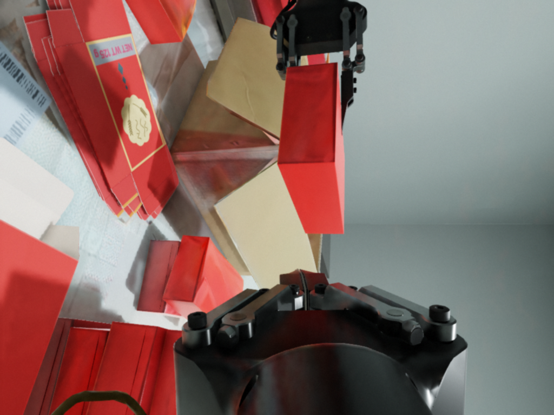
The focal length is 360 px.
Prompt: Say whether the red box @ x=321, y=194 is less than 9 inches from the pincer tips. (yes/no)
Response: yes

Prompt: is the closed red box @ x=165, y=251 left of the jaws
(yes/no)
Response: yes

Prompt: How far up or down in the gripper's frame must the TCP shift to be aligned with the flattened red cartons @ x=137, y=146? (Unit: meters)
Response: 0.093 meters up

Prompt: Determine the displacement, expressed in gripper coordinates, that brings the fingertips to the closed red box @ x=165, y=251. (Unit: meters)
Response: 0.171 meters left; 0.053 meters down; 0.271 meters forward

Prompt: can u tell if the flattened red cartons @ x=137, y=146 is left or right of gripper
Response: left

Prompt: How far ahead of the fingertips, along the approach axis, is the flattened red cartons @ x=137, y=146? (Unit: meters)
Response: approximately 0.258 meters

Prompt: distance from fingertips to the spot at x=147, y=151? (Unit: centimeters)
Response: approximately 35.1 centimeters

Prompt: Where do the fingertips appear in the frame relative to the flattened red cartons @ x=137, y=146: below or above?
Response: below

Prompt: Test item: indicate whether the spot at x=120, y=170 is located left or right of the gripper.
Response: left

